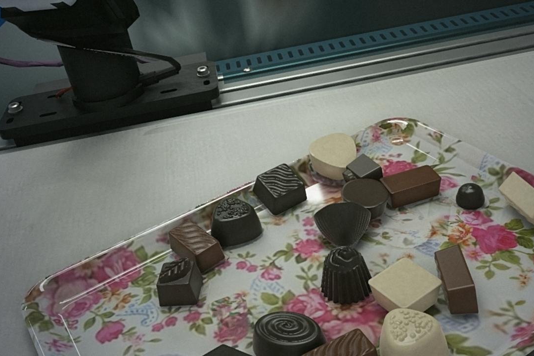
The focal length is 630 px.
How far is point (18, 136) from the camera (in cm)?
56.1
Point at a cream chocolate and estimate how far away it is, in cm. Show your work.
Location: (335, 161)
Edges: (312, 164), (356, 149)
Span in pixels = √((356 - 312)² + (164 - 149)²) = 46 px
Actual span ≈ 3.1 cm
Depth = focal length × actual span / span in pixels = 630 × 3.1 / 46 = 42.5 cm
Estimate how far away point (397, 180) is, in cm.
40.0
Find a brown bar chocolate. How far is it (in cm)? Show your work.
Location: (191, 244)
Edges: (172, 228), (217, 263)
Span in pixels = √((217 - 172)² + (263 - 228)²) = 57 px
Actual span ≈ 3.6 cm
Depth = focal length × actual span / span in pixels = 630 × 3.6 / 57 = 39.8 cm
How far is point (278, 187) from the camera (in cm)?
40.6
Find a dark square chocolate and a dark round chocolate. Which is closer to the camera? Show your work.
Dark square chocolate: at (285, 188), depth ≈ 40.7 cm
Dark round chocolate: at (348, 268), depth ≈ 32.8 cm
Compare the depths: 32.8 < 40.7
Closer: dark round chocolate
